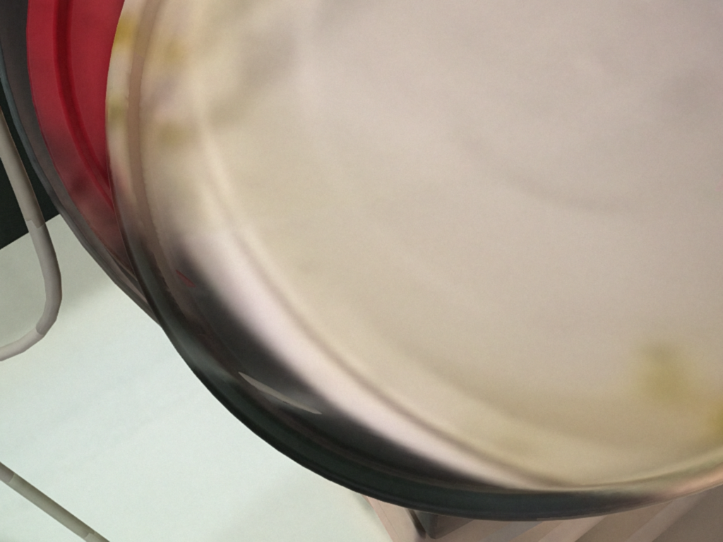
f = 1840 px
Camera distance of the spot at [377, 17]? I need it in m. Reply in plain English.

0.500 meters, roughly.

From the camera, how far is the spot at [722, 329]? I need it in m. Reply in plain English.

Maybe 0.458 meters.

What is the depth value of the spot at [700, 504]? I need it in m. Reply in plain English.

Roughly 0.704 meters.

